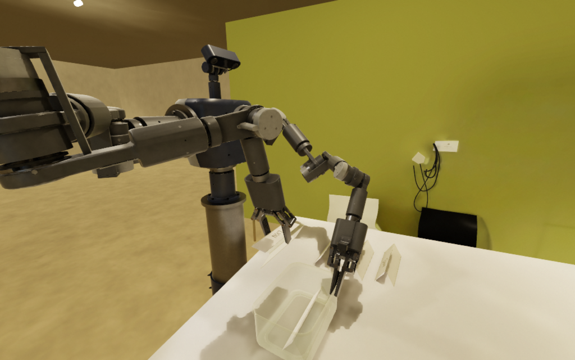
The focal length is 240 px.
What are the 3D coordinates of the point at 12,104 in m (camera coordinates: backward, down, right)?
(-0.256, -0.080, -0.290)

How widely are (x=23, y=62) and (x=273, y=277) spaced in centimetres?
77.5

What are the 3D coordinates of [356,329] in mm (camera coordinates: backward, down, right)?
(-634, 389, 180)

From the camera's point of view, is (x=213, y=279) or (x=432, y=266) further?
(x=213, y=279)

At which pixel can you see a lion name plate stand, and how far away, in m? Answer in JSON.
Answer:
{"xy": [273, 242], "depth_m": 0.637}

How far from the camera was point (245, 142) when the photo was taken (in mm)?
509

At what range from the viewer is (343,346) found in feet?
1.926

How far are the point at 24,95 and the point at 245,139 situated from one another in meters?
0.313

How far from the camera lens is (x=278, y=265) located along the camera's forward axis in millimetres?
900

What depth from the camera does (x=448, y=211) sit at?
1.934m

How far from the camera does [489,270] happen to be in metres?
0.861

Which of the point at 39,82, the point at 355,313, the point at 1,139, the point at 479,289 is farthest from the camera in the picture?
the point at 479,289

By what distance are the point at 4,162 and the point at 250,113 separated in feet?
1.053

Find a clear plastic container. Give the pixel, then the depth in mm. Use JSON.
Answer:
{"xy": [281, 306], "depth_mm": 711}

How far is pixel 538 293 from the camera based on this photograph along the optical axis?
0.748m

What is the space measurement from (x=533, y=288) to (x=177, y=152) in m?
1.098

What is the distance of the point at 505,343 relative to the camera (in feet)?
1.934

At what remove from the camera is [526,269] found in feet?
2.837

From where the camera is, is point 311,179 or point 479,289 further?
point 311,179
